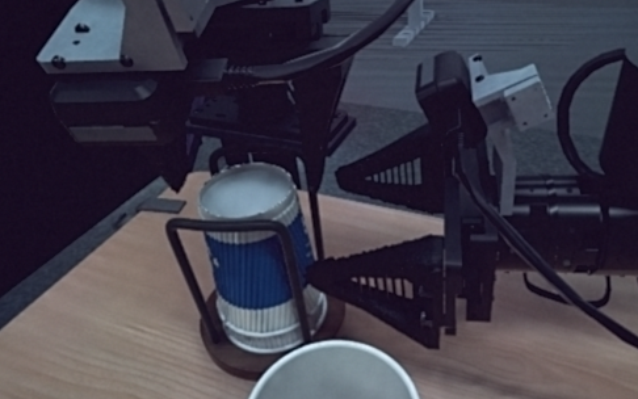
Measured from the camera, the farther of the point at (583, 104) and the brown round cup holder at (230, 364) is the point at (583, 104).
By my estimate, the point at (33, 337) is 14.7 inches from the camera.
The brown round cup holder at (230, 364) lies at a distance from the point at (502, 181) of about 8.2 inches.
The actual distance between the point at (366, 242) and the point at (474, 88) is close to 8.6 inches.
The point at (45, 171) lies at roughly 52.4 inches from the camera.
Between the point at (167, 288) and the point at (45, 171), the distance is 44.2 inches.
Weighing the point at (474, 88) against the point at (167, 288) for camera distance, the nearer is the point at (474, 88).
From the viewpoint of this photo, the point at (366, 242) is 16.5 inches away.
